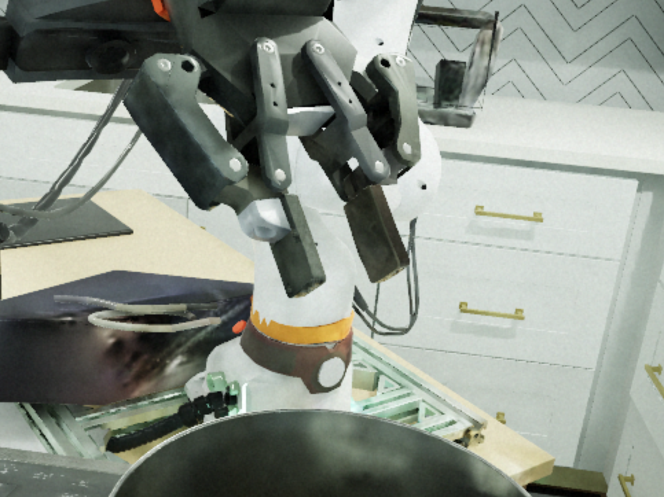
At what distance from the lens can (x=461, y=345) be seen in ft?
6.665

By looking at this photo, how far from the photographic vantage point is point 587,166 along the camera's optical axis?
1888 millimetres

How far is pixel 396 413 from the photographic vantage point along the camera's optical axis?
110.4cm

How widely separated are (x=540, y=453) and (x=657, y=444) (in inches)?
29.89

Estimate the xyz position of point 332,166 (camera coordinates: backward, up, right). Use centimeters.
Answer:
(-37.6, 3.6, 0.0)

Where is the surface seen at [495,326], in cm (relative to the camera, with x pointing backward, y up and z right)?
(-200.8, -18.1, 38.0)

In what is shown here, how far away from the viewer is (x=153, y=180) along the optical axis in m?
1.948

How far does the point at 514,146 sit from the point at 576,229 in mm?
244

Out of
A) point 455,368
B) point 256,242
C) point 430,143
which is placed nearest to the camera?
point 430,143

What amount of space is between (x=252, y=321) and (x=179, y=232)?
2.673 feet

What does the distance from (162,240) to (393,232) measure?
4.419 ft

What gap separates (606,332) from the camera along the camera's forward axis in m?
2.016

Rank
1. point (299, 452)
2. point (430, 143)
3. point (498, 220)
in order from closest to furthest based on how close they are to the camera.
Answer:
point (299, 452)
point (430, 143)
point (498, 220)

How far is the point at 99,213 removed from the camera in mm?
1738

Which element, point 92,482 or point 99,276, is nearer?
point 92,482

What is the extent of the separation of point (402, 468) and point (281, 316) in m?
0.462

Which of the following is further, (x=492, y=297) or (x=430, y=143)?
(x=492, y=297)

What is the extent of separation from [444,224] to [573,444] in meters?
0.647

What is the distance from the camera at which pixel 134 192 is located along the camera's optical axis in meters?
1.924

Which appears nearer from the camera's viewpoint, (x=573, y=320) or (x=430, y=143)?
(x=430, y=143)

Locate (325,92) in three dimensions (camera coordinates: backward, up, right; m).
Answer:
(-0.364, 0.067, -0.003)

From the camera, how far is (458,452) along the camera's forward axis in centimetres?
42.5

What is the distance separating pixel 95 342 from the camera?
0.974 meters
